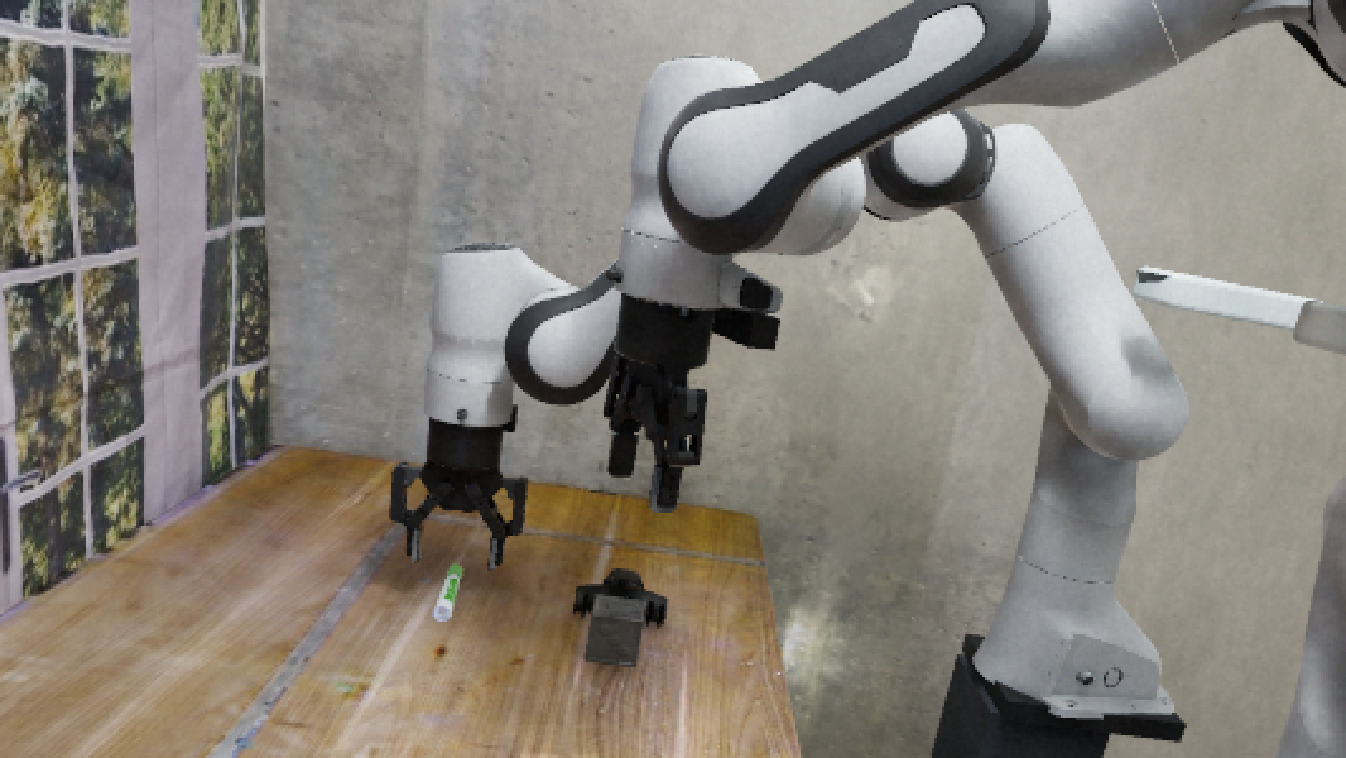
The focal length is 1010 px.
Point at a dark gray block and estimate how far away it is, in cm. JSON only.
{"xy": [625, 632], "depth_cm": 103.2}
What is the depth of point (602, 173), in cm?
147.5
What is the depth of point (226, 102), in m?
1.240
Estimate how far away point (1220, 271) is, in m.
1.568
